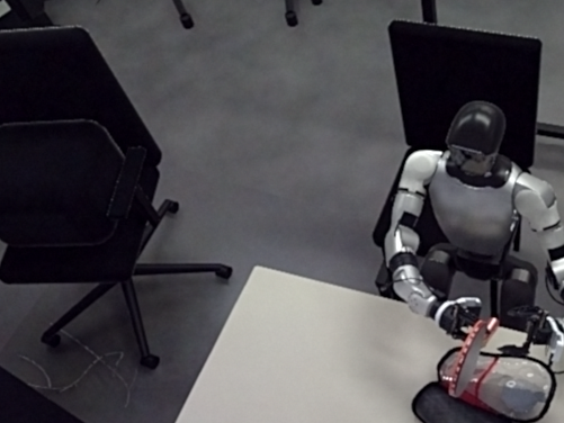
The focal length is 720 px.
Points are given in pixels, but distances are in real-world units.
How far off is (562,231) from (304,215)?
5.010 feet

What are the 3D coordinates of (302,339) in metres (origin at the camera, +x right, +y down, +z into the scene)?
(0.053, 0.324, 1.815)

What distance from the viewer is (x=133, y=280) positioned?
3.026m

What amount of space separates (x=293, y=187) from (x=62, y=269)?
3.364ft

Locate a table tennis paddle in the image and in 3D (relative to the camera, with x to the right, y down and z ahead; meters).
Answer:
(472, 343), at (0.355, 0.247, 1.300)

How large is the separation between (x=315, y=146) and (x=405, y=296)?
5.599 ft

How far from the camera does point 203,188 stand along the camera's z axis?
10.566ft

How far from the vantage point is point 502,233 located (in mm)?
1677

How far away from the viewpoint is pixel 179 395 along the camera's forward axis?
105.28 inches

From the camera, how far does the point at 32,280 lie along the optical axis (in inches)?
99.90

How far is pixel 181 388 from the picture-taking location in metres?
2.687

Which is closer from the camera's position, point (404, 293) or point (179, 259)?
point (404, 293)

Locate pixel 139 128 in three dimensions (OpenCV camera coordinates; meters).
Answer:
(-0.472, -0.276, 2.528)

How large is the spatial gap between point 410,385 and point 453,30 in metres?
0.971

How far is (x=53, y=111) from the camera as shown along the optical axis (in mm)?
2481

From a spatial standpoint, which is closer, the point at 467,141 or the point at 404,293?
the point at 467,141

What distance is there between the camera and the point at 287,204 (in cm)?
305.7
